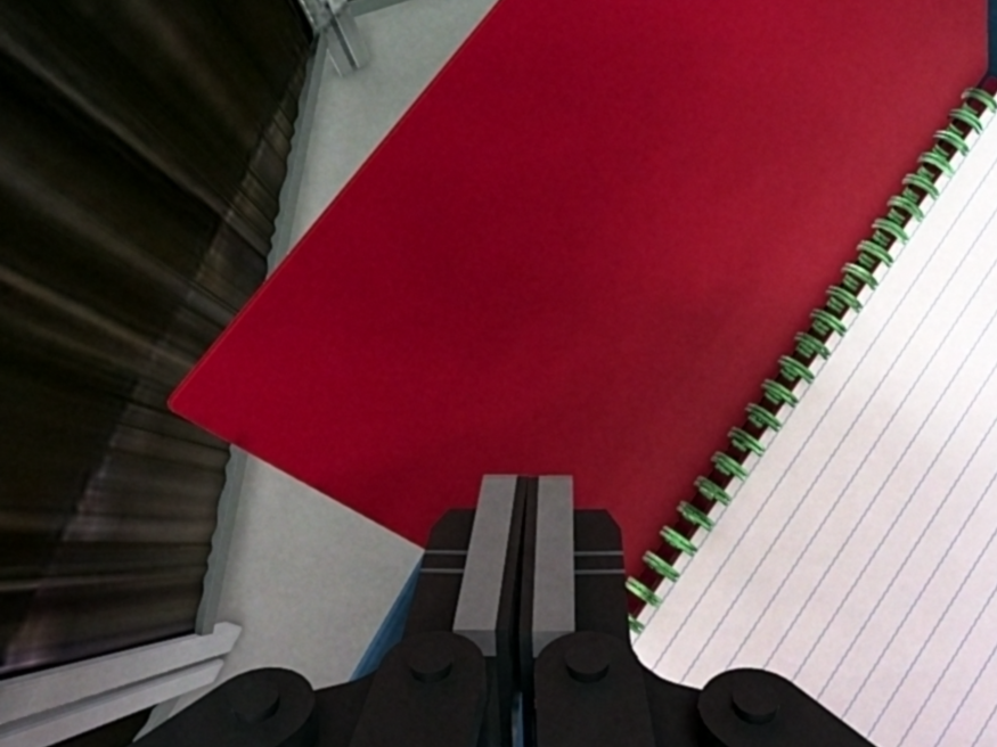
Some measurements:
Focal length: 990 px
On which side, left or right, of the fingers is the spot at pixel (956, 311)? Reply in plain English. For alignment with the spot at pixel (956, 311), the direction of travel is right.
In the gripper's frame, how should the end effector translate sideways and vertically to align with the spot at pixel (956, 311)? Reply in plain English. The sideways and vertical offset from the gripper's axis to the spot at pixel (956, 311) is 11.5 centimetres right and 2.1 centimetres down.
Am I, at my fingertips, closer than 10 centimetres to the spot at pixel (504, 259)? yep
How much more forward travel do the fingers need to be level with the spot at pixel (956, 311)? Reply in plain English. The forward distance from the fingertips along the gripper's axis to the spot at pixel (956, 311) is 14.0 centimetres.
